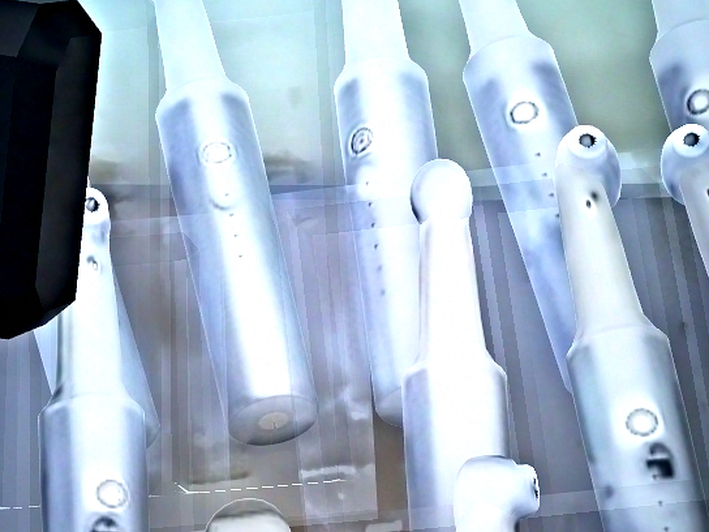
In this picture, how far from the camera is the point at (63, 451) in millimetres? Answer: 817 millimeters
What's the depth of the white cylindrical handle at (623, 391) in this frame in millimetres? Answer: 818 millimeters
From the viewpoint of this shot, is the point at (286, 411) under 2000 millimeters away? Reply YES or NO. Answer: YES
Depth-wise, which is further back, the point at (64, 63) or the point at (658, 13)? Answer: the point at (658, 13)
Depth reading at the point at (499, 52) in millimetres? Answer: 924 millimeters
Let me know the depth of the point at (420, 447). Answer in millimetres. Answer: 818 millimeters
